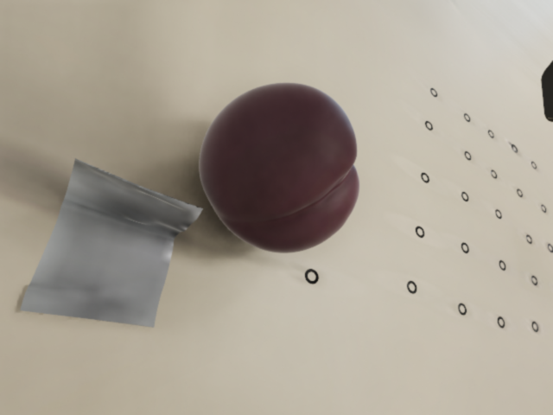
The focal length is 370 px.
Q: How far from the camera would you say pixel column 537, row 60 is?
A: Looks like 0.345 m.
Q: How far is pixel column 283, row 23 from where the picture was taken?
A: I'd say 0.184 m.
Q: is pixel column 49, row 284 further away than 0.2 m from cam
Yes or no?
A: No
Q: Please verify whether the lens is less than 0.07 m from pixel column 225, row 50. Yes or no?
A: No
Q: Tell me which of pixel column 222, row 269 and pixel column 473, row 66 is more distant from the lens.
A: Pixel column 473, row 66 is further.
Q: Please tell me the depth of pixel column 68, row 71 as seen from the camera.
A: Its depth is about 0.125 m.
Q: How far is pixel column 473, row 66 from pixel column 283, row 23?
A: The distance is about 0.170 m.
